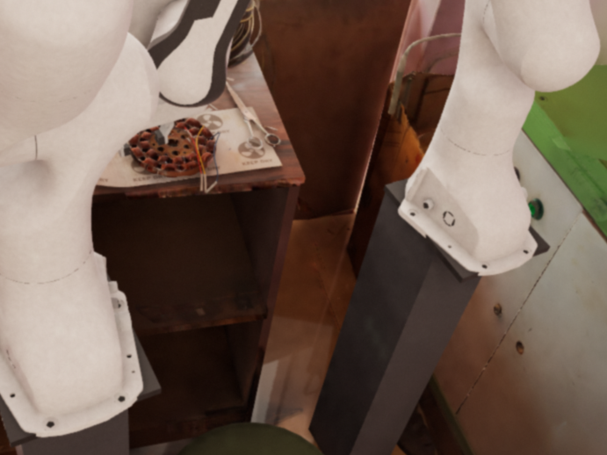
(1) Work out which of the metal scissors at (246, 116) and the hose at (398, 84) is closer to the camera.
Solution: The metal scissors
(2) Ranking pixel (197, 359) and pixel (567, 93) by distance from the camera, which comes out farther?
Solution: Pixel (197, 359)
(3) Which lies at the greater depth: pixel (376, 303) or pixel (471, 170)?
Solution: Pixel (376, 303)
